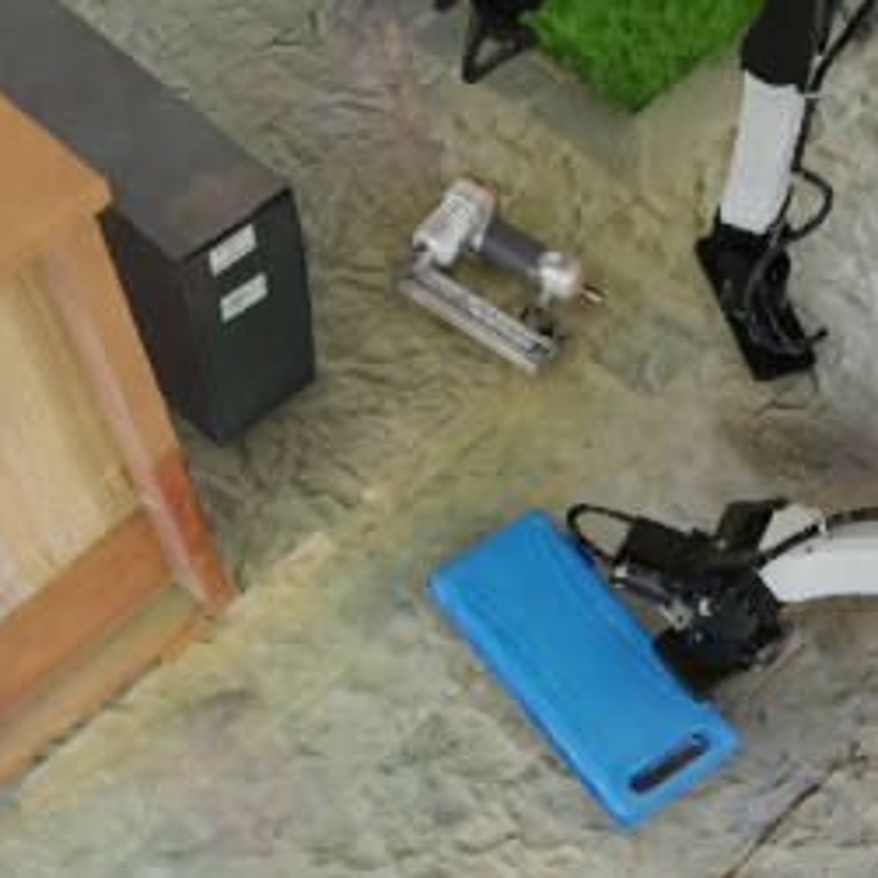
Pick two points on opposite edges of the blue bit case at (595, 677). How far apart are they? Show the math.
True size ≈ 31.7 cm
Opposite edges: (483, 539), (685, 788)
Apparent size = √((685 − 483)² + (788 − 539)²) = 321 px
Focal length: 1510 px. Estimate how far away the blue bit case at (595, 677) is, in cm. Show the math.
Distance from the camera = focal length × true size ÷ apparent size = 1510 × 31.7 ÷ 321 = 149.1 cm
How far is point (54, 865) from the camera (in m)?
1.421
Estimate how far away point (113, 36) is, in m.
1.912
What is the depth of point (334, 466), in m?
1.604
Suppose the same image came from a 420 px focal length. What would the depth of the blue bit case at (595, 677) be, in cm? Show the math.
Distance from the camera = focal length × true size ÷ apparent size = 420 × 31.7 ÷ 321 = 41.5 cm
